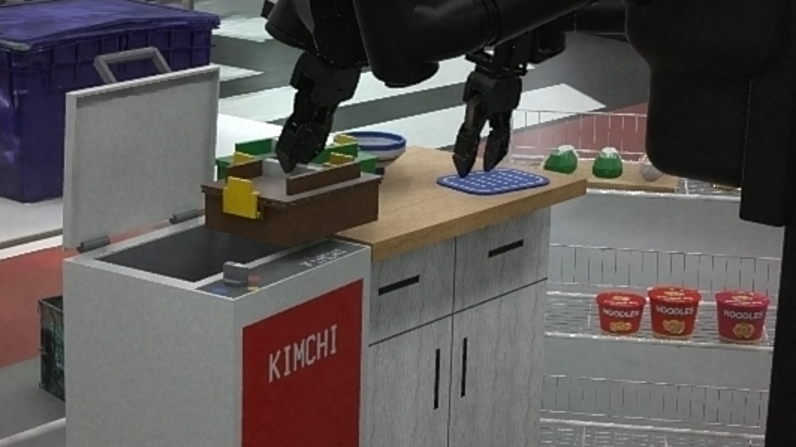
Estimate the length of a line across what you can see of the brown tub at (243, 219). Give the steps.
Physical span ≈ 24.2 cm
Opposite edges: (205, 209), (378, 215)
Span in the image = √((378 − 205)² + (215 − 209)²) = 173 px
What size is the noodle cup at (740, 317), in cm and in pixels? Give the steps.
Physical span ≈ 8.4 cm
Opposite edges: (716, 317), (766, 317)
Span in the image = 766 − 716 = 50 px
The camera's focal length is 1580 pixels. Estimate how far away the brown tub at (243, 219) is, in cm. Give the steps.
Distance from the camera = focal length × physical span ÷ span in the image = 1580 × 24.2 ÷ 173 = 221.0 cm
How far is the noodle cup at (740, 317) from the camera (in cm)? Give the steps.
Distance from the camera = focal length × physical span ÷ span in the image = 1580 × 8.4 ÷ 50 = 265.4 cm
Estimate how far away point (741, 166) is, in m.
1.934
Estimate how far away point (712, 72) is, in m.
1.922
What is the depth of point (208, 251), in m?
2.292
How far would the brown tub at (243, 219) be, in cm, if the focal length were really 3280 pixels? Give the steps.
Distance from the camera = focal length × physical span ÷ span in the image = 3280 × 24.2 ÷ 173 = 458.8 cm
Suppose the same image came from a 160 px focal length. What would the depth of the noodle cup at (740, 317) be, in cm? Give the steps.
Distance from the camera = focal length × physical span ÷ span in the image = 160 × 8.4 ÷ 50 = 26.9 cm
